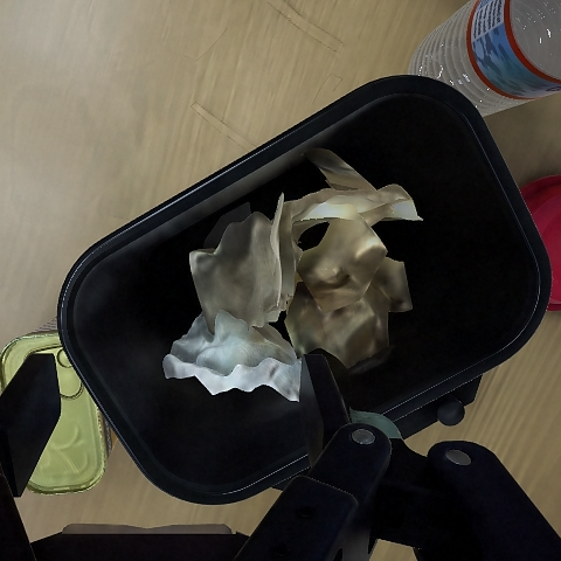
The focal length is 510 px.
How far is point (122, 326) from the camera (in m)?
0.27
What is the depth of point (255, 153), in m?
0.20
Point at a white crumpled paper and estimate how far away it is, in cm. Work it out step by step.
Pixel: (257, 354)
Edges: (230, 389), (235, 318)
Span in the image = sqrt((235 - 230)**2 + (389 - 318)**2) = 71 px
Physical span ~ 3.4 cm
Distance = focal length * physical span / span in the image = 510 * 3.4 / 71 = 24.4 cm
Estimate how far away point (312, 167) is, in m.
0.36
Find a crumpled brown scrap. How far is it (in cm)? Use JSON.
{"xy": [228, 262], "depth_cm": 23.8}
